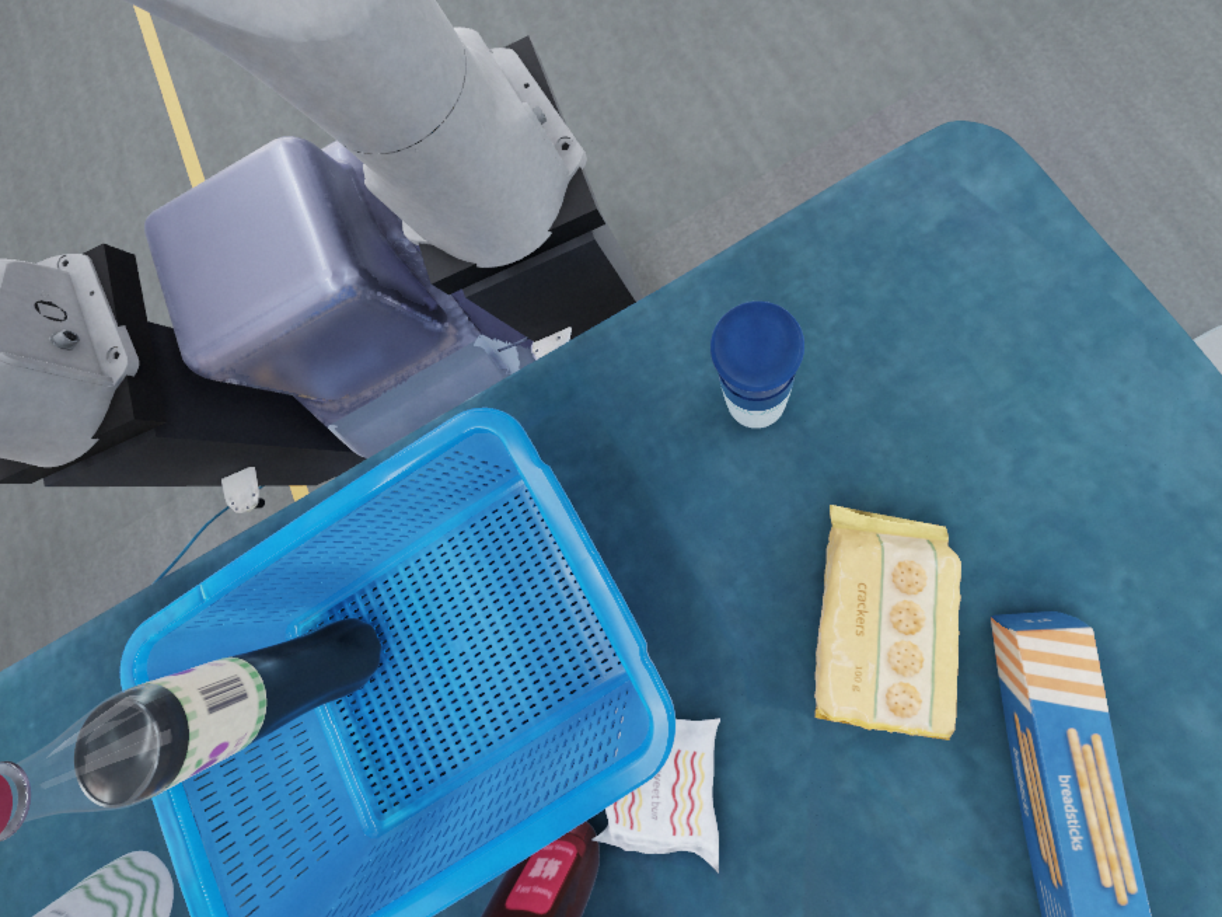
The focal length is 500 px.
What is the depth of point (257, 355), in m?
0.505
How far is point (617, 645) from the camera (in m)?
0.318
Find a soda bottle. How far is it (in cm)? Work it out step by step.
Pixel: (152, 735)
Endpoints: (153, 680), (199, 772)
Size in the image = sqrt((199 - 153)^2 + (772 - 680)^2) = 103 px
True size ≈ 6.2 cm
Distance from the camera = focal length * true size / size in the image = 500 * 6.2 / 103 = 30.1 cm
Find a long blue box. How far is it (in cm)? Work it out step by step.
Pixel: (1071, 868)
Endpoints: (1017, 794), (1120, 772)
Size in the image = sqrt((1120 - 1017)^2 + (794 - 772)^2) = 105 px
True size ≈ 7.0 cm
Distance from the camera = focal length * true size / size in the image = 500 * 7.0 / 105 = 33.3 cm
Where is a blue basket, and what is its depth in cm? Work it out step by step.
Pixel: (408, 860)
Endpoints: (165, 840), (605, 565)
Size in the image = sqrt((605 - 165)^2 + (840 - 565)^2) = 519 px
True size ≈ 35.6 cm
Distance from the camera = focal length * true size / size in the image = 500 * 35.6 / 519 = 34.3 cm
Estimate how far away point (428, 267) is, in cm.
46.9
